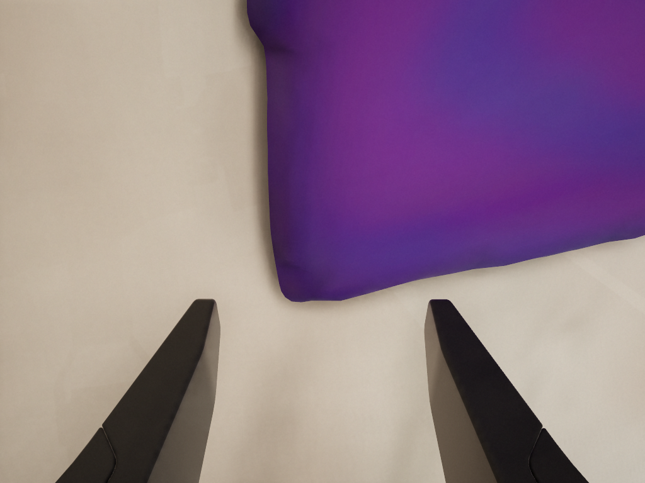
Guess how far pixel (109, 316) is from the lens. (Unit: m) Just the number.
0.162
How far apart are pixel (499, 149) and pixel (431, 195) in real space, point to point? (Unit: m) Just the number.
0.021
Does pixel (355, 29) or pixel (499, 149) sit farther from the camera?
pixel (499, 149)
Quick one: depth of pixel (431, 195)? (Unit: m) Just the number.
0.157
